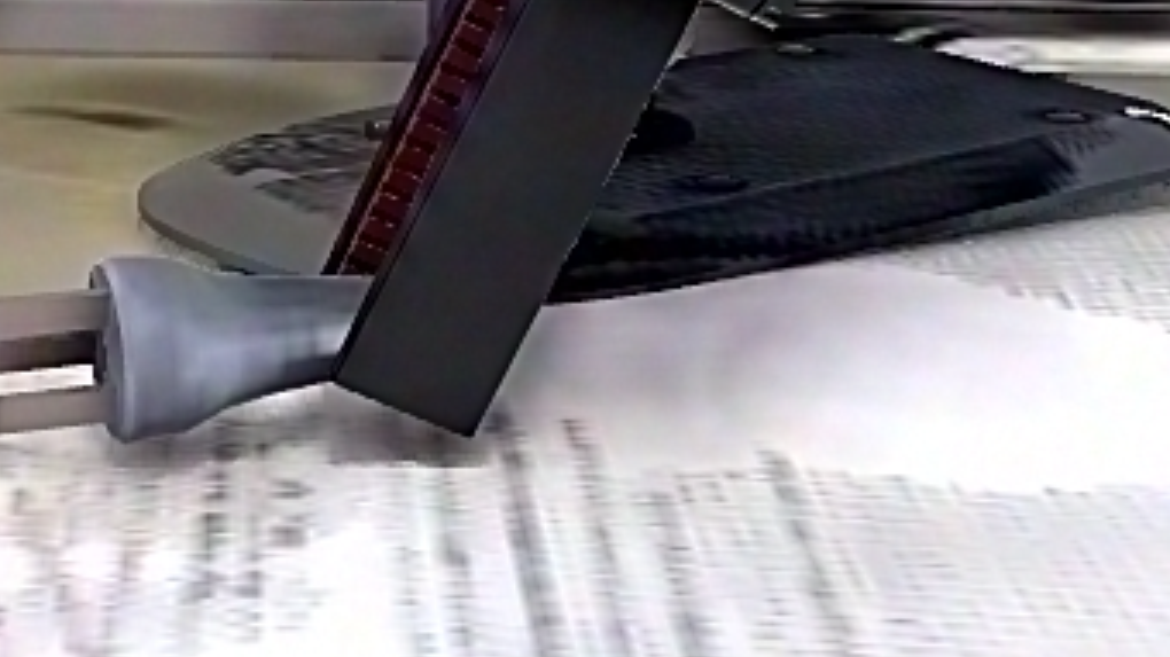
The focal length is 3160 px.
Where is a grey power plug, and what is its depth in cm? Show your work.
Position in the image: (273, 328)
Endpoints: (172, 258), (172, 436)
Span in pixels = 436 - 258 = 178 px
Real span ≈ 2.6 cm
Depth = focal length * real span / span in pixels = 3160 * 2.6 / 178 = 46.2 cm
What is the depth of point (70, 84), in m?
0.71
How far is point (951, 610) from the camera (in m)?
0.42
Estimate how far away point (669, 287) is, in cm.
56.9
